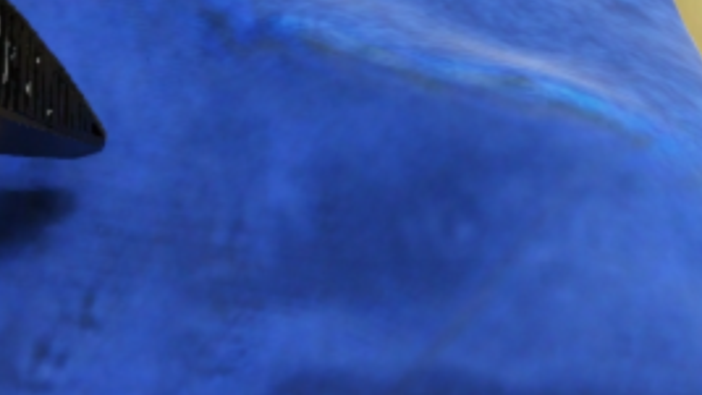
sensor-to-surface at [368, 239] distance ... 44.9 centimetres.
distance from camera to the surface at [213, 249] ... 45.0 centimetres.
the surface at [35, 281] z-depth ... 44.4 centimetres.
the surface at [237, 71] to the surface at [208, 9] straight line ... 2.5 centimetres.
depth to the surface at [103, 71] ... 47.4 centimetres.
